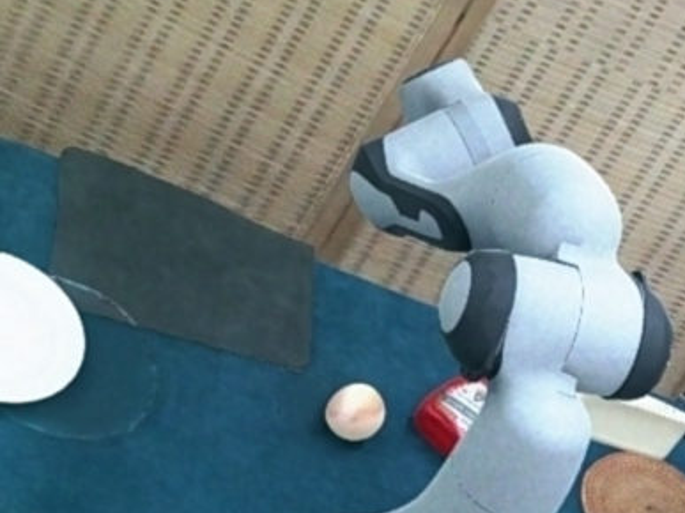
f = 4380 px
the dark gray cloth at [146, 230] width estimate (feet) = 1
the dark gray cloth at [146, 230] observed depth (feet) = 16
